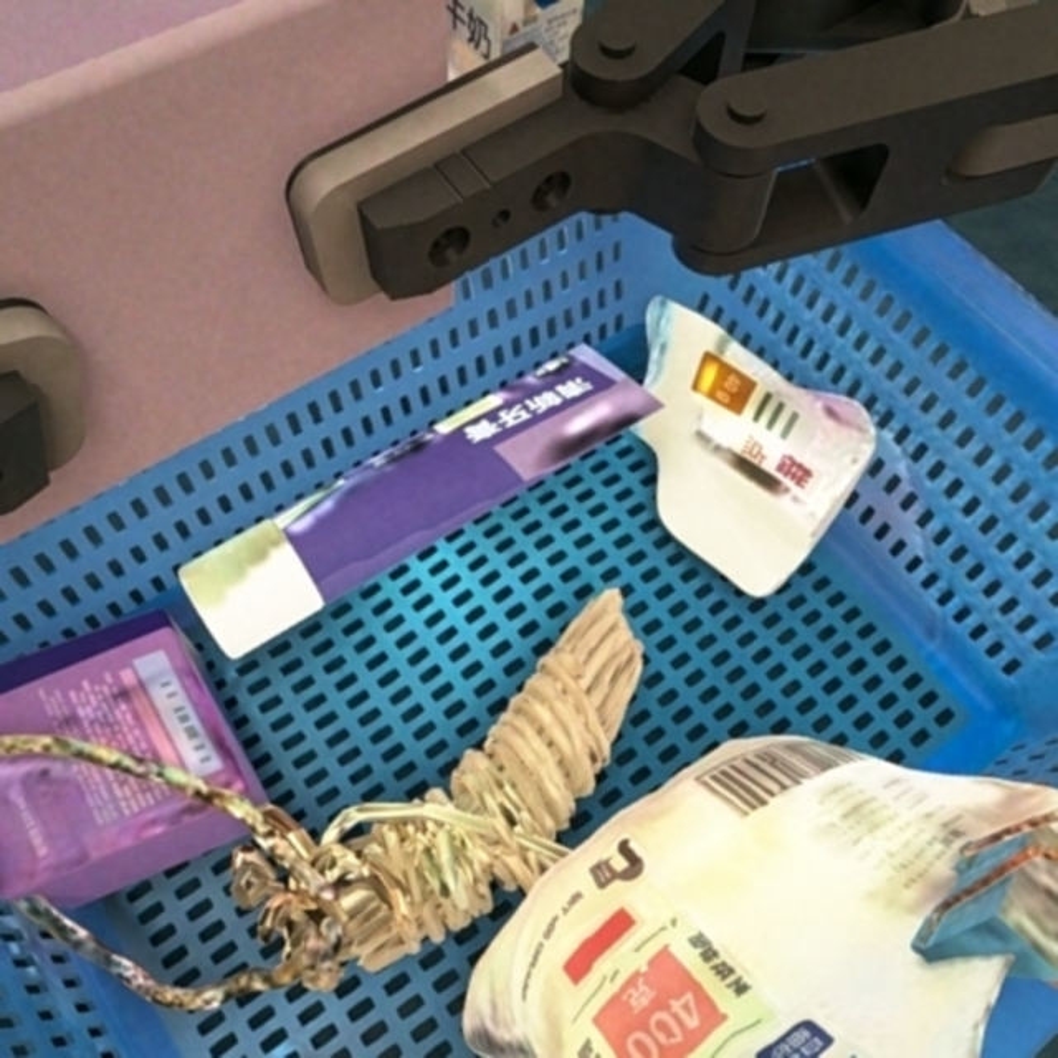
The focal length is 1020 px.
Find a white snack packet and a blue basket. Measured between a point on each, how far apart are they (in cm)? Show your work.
White snack packet: at (766, 470), depth ≈ 33.6 cm
Blue basket: at (1025, 377), depth ≈ 28.9 cm
Offset across the image ≈ 6.7 cm
Depth offset = 33.6 - 28.9 = 4.7 cm
Distance = √(offset across the image² + depth offset²) = √(6.7² + 4.7²) = 8.2 cm
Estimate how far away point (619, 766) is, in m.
0.33
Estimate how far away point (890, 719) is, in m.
0.34
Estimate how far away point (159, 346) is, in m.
0.13
